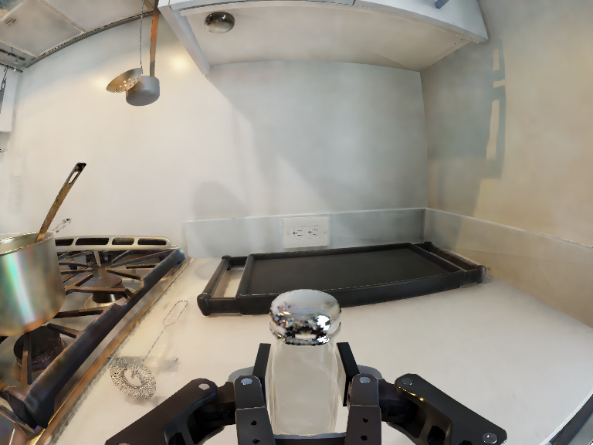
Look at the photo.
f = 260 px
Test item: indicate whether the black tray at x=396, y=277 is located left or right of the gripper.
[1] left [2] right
2
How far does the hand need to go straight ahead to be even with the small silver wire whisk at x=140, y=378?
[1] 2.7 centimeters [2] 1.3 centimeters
1
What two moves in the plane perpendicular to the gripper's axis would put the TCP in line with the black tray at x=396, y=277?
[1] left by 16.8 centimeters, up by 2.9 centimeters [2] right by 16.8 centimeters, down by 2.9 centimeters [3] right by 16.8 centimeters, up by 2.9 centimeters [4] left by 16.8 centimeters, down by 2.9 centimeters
2
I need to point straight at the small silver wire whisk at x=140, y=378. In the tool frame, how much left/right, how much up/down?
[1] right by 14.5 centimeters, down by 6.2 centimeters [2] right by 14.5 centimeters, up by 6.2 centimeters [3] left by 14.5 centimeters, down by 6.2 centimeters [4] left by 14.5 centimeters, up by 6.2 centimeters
3
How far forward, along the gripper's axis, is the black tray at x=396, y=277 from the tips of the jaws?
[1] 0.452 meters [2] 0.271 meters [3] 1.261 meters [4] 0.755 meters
2
